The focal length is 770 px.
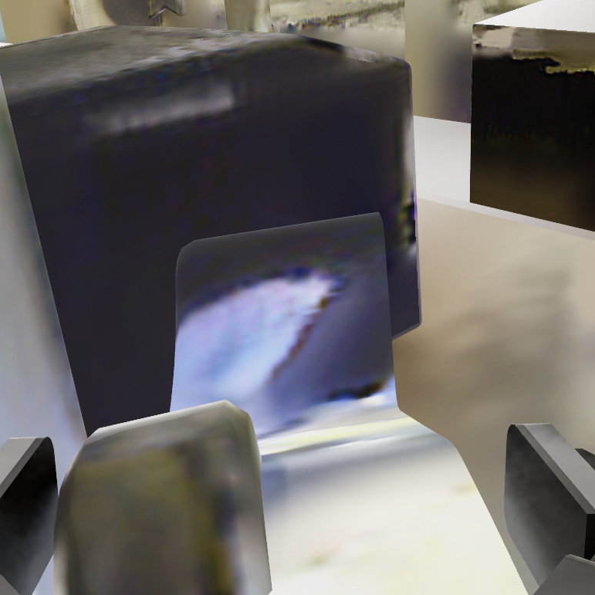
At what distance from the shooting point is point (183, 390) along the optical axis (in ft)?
0.825

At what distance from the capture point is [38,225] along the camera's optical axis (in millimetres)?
274

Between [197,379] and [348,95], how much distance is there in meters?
0.159

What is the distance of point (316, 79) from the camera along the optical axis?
1.089ft

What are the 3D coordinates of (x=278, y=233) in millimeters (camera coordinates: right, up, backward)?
(-7, 24, -288)

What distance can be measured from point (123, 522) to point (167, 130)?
19.3 cm

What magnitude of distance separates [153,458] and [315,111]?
0.737 feet

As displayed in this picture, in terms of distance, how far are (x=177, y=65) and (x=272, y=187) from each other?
6.6cm

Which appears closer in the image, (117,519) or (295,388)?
(117,519)

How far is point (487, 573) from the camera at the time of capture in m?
0.131

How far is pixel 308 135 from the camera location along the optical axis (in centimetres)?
33.7

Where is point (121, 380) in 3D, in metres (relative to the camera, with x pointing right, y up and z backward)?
(-0.071, -0.033, -0.311)

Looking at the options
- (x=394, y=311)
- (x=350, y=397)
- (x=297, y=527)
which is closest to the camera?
(x=297, y=527)

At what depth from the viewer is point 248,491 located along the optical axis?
14.0 cm

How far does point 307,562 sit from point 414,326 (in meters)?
0.283

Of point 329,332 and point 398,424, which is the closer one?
point 398,424

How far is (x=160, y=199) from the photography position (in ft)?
0.987

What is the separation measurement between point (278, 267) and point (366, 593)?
0.518 ft

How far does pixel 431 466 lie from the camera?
16.5 cm

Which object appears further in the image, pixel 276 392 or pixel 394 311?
pixel 394 311

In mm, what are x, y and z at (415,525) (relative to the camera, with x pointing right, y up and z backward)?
(22, -43, -146)

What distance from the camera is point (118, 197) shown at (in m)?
0.290

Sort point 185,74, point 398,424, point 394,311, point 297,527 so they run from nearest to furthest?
point 297,527 < point 398,424 < point 185,74 < point 394,311
